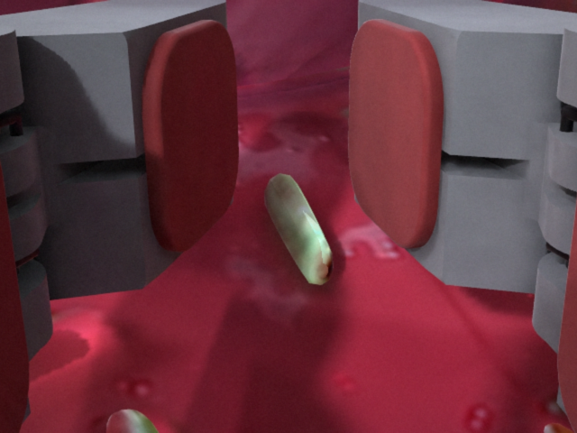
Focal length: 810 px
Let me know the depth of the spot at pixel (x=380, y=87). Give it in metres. Roughly 0.12 metres.
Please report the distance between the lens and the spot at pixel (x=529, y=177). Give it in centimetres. Looks like 10 centimetres.
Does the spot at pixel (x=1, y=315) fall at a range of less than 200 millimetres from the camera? Yes
